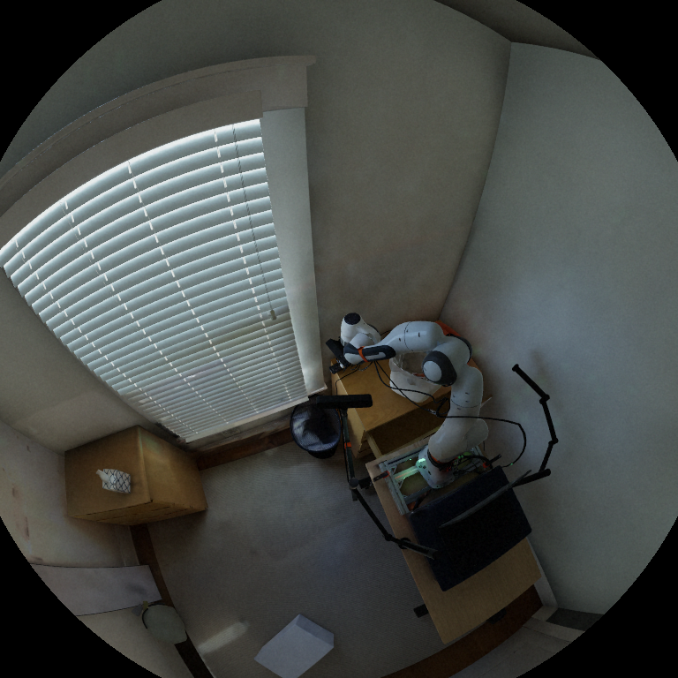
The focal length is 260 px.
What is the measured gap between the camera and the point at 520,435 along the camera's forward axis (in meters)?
1.270

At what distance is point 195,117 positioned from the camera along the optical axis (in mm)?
371

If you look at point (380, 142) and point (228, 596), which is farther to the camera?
point (228, 596)

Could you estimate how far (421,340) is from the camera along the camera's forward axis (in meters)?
0.824

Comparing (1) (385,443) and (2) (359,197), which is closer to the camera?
(2) (359,197)

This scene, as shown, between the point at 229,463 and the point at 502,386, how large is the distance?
6.647ft

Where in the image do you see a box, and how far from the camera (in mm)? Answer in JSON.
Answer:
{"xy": [313, 636], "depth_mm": 856}

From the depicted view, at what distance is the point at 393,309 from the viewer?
4.865 ft

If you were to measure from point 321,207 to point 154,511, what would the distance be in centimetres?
192.7

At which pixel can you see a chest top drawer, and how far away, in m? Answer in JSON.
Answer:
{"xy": [154, 504], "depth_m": 1.008}

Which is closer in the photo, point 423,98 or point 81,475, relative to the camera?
point 423,98

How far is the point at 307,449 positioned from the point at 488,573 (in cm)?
125.4

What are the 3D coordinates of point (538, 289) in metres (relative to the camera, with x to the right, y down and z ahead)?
(0.924, -0.231, 0.960)

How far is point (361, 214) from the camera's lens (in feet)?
3.024

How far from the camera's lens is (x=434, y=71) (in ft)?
1.726

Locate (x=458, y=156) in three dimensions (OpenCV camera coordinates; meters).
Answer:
(0.510, -0.777, 0.855)

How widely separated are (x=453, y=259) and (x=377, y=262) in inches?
21.60

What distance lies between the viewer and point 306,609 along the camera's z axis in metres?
1.114

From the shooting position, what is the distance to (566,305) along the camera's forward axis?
32.91 inches
